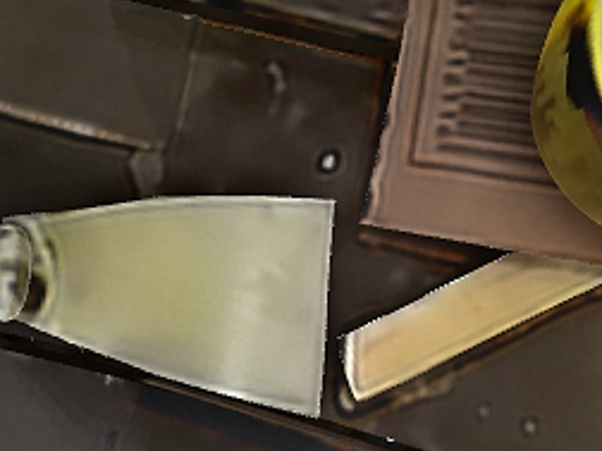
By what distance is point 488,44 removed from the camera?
0.224 m

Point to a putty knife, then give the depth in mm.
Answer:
(166, 301), 214 mm

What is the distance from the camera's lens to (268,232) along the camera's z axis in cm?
22.1

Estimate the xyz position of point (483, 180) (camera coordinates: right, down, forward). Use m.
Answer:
(0.045, -0.011, 0.220)

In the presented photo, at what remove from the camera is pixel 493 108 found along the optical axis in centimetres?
22.2

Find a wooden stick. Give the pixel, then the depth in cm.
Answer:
[493, 297], 22.1 cm

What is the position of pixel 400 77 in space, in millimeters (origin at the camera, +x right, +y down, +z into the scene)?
(25, -38, 225)

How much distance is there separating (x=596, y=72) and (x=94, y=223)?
0.398ft

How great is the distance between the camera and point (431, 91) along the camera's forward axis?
0.224 meters

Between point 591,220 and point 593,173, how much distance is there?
2.9 cm

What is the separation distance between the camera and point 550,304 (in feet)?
0.723

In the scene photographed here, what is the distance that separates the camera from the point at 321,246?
0.224 m

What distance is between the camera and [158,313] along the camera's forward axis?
21.3cm

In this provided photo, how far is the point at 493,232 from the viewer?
21.9 centimetres
